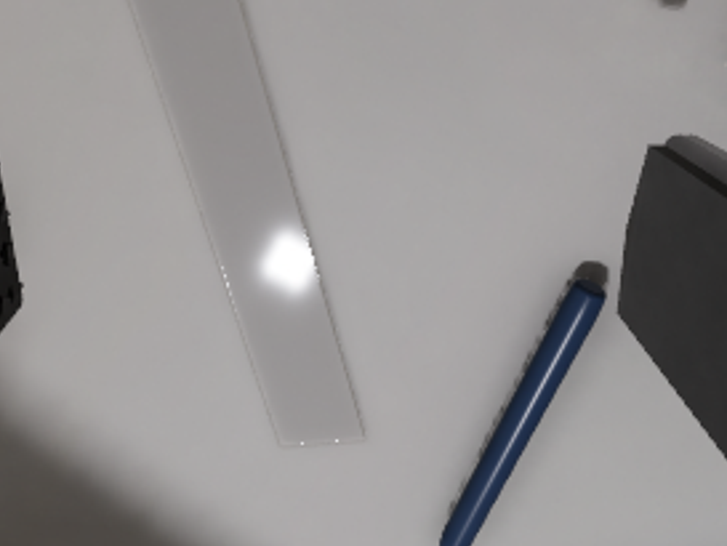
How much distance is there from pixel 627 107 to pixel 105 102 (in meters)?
0.117

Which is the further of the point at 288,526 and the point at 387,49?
the point at 288,526

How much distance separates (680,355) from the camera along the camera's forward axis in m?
0.082

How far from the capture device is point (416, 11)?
138 millimetres

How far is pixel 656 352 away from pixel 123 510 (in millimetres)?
186

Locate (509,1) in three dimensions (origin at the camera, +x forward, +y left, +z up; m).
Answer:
(0.135, -0.029, 0.055)

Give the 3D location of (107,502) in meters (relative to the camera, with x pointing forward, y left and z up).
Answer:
(0.219, 0.083, -0.073)

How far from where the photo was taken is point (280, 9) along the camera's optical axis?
0.457 ft

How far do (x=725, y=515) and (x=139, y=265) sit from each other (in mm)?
164

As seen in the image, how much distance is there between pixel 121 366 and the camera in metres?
0.191

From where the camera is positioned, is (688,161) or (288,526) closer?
(688,161)

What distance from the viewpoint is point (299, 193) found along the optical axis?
16.0cm

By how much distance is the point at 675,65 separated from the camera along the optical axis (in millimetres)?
139

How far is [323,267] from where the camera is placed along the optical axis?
16.9 cm

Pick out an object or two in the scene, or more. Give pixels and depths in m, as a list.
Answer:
- blue pen (547,376): 0.168 m

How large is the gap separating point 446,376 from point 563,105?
0.245 feet

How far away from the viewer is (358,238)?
164mm

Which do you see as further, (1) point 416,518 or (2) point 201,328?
(1) point 416,518
